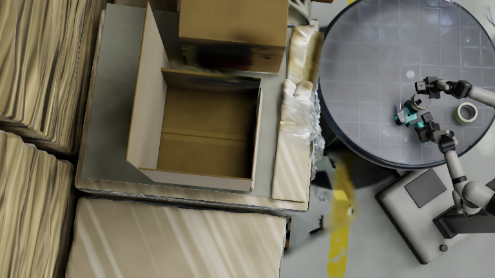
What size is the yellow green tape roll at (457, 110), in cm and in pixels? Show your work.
True size ≈ 9.6 cm
Opposite edges: (461, 104), (470, 122)
Size in pixels = √((470 − 461)² + (122 − 104)²) = 20 px
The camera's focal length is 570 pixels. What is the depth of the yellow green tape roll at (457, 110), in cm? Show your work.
Distance = focal length × true size ÷ size in pixels = 570 × 9.6 ÷ 20 = 273.6 cm
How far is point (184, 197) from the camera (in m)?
2.466
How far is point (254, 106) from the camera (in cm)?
252.0
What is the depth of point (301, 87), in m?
2.501
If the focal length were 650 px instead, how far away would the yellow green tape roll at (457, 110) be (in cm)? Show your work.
Distance = focal length × true size ÷ size in pixels = 650 × 9.6 ÷ 20 = 312.0 cm
